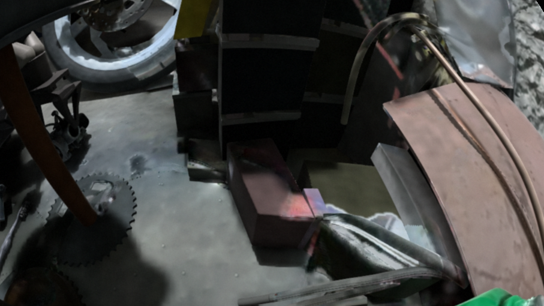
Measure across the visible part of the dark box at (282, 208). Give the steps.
Real size: about 14.2 cm
Edges: (254, 139), (298, 248)
Apparent size = sqrt((298 - 254)^2 + (248 - 139)^2) = 118 px
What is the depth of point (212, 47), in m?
0.289
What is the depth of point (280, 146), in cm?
34.1
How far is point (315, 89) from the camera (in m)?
0.307
